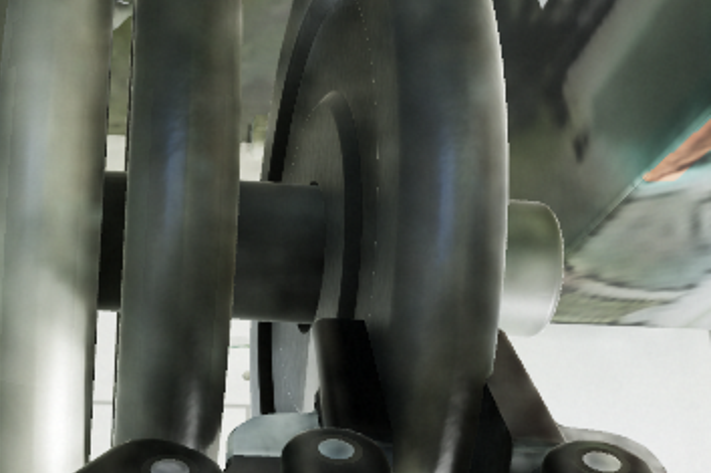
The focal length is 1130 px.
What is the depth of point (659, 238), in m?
1.404
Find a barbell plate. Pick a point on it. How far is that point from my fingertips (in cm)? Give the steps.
Where the fingertips would meet: at (399, 382), depth ~ 16.9 cm
Barbell plate: at (166, 79), depth ~ 14.3 cm
Forward = object depth - fingertip depth = 14.3 - 16.9 = -2.6 cm
Right of the fingertips ~ -3.4 cm
Down from the fingertips ~ -4.0 cm
Total distance = sqrt(forward**2 + right**2 + down**2) = sqrt((-2.6)**2 + (-3.4)**2 + (-4.0)**2) = 5.9 cm
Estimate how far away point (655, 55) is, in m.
1.245
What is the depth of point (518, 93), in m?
1.623
